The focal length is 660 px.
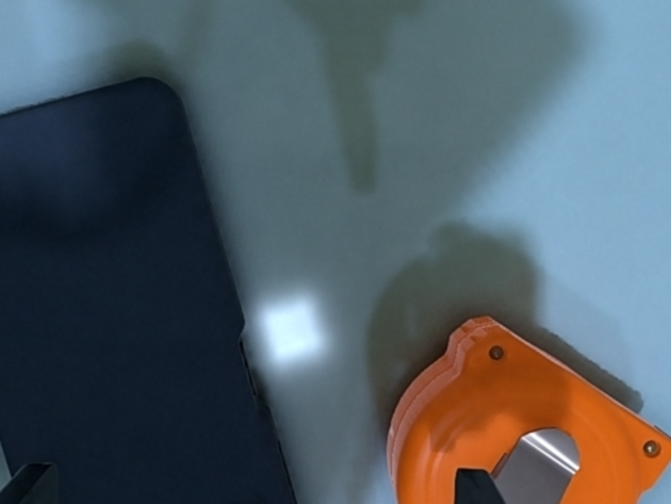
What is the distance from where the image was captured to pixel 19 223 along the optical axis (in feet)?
0.614

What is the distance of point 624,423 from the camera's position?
0.189m

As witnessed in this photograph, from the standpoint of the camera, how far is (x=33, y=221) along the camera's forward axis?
18.7 centimetres

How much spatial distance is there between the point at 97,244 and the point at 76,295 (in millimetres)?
16

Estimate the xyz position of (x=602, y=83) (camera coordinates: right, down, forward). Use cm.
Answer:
(8.1, -5.2, 20.3)

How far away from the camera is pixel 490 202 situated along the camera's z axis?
0.206 m

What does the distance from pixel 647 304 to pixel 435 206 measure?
73mm

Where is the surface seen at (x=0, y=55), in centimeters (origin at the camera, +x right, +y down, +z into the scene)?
(-10.2, -6.0, 19.2)

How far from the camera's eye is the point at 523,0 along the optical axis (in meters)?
0.198

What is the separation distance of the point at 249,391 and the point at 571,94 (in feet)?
0.434

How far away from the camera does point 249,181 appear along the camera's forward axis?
7.92 inches

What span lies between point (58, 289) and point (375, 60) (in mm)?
116

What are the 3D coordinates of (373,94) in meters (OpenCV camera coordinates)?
(0.011, -0.049, 0.200)

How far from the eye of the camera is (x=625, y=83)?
0.667ft

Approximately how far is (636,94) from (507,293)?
7.2cm

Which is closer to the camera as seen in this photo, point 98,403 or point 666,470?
point 98,403

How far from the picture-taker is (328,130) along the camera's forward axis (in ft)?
0.657

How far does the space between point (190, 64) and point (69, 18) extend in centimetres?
3.9

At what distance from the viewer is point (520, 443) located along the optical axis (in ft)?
0.602
